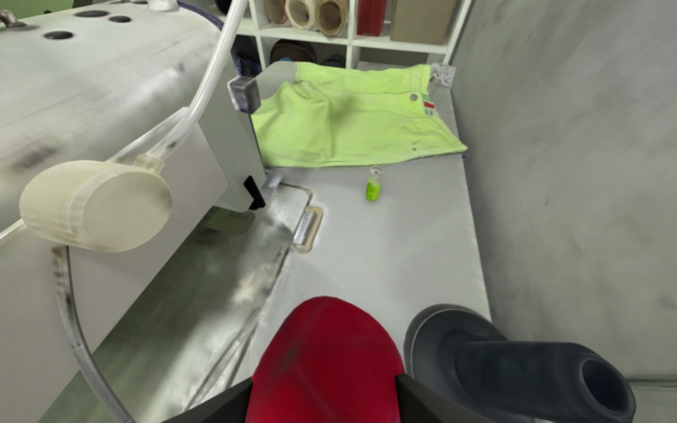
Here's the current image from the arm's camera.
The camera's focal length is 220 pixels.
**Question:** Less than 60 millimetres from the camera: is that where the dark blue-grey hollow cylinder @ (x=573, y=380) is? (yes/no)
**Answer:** no

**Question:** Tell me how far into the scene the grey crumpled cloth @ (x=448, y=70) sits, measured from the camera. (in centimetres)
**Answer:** I'd say 61.5 centimetres.

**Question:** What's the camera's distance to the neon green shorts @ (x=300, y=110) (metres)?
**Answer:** The neon green shorts @ (x=300, y=110) sits about 0.469 metres away.

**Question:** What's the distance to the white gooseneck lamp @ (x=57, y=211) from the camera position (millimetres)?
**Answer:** The white gooseneck lamp @ (x=57, y=211) sits about 71 millimetres away.

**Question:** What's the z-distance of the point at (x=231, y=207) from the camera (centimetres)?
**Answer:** About 22.5 centimetres.

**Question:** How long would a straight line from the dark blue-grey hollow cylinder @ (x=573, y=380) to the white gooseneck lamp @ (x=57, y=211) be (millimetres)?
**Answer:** It's about 240 millimetres.

